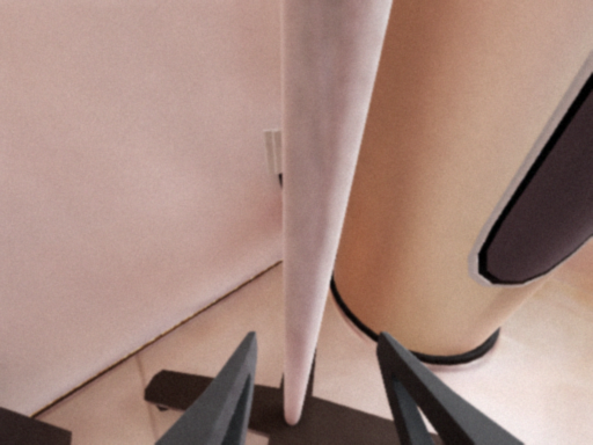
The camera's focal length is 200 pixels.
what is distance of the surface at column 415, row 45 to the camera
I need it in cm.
19.9
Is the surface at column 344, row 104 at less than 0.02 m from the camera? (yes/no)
no
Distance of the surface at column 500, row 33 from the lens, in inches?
6.2
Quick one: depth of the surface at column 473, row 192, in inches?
8.5
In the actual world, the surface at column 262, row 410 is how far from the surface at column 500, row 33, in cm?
48.3
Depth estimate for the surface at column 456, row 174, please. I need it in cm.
21.6
